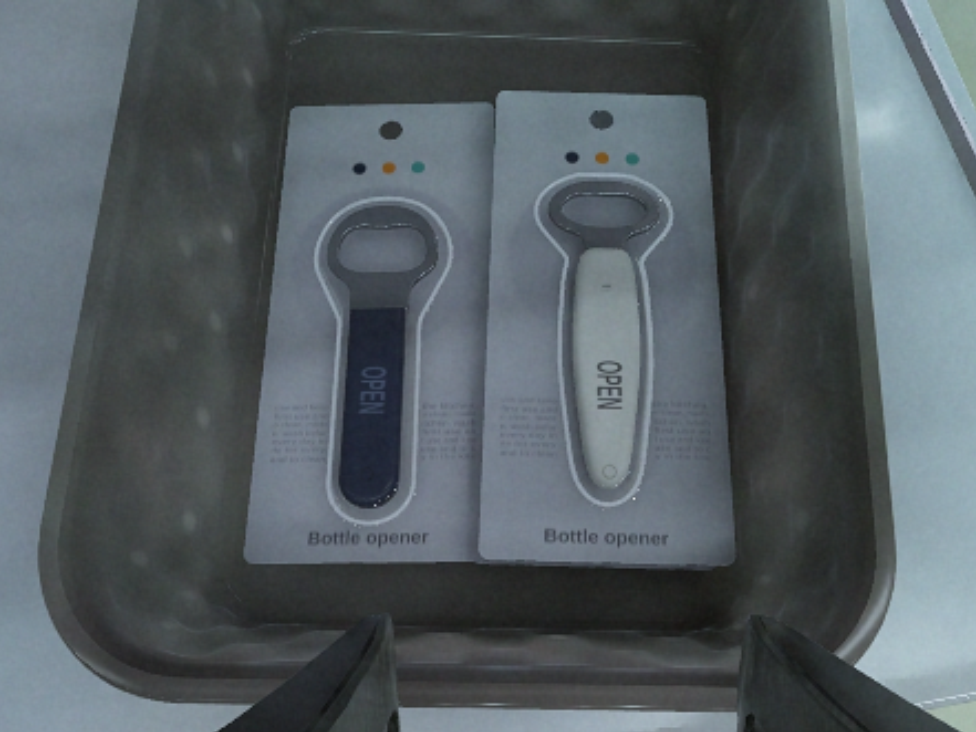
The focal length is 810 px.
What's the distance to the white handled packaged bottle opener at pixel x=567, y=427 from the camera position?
approximately 23.7 centimeters
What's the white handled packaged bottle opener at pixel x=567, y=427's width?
approximately 7.2 centimeters
